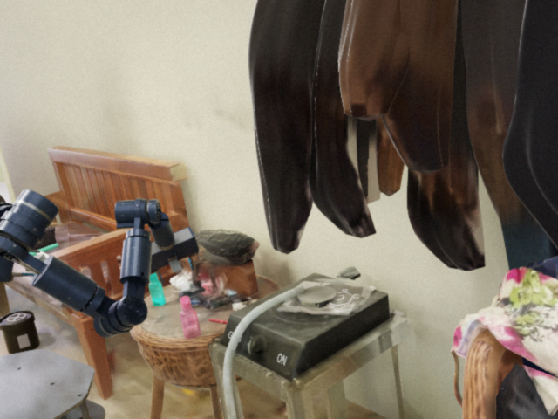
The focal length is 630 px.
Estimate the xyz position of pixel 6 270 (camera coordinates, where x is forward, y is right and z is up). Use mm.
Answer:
(2473, -1064, -237)

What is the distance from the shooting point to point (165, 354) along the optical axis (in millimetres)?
1950

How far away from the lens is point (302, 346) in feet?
5.08

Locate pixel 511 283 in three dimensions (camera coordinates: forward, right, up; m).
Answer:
(1.141, 0.419, -0.133)

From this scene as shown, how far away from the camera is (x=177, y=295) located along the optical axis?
2.24 metres

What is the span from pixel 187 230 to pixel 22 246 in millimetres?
492

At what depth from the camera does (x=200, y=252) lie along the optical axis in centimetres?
226.4

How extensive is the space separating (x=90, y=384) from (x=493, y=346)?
1235 millimetres

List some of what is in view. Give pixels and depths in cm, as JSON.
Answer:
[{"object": "pink bottle", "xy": [193, 323], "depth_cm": 189.4}, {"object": "green bottle", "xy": [153, 284], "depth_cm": 215.3}, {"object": "printed plastic bag", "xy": [351, 296], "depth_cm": 173.9}, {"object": "grey hose", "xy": [291, 292], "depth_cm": 176.5}, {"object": "floral cloth", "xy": [533, 333], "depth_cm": 103.5}, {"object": "black bag", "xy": [230, 241], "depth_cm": 208.7}]

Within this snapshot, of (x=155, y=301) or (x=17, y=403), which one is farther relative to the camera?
(x=155, y=301)

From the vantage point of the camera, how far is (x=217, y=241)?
6.839ft

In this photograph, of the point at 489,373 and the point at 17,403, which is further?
the point at 17,403

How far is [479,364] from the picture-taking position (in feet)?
3.46

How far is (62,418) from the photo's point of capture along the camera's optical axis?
1.91m

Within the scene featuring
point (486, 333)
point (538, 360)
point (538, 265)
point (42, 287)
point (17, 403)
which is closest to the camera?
point (538, 360)

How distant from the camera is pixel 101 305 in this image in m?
1.54

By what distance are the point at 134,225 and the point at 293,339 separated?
0.49 meters

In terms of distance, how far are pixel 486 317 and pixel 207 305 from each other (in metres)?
1.15
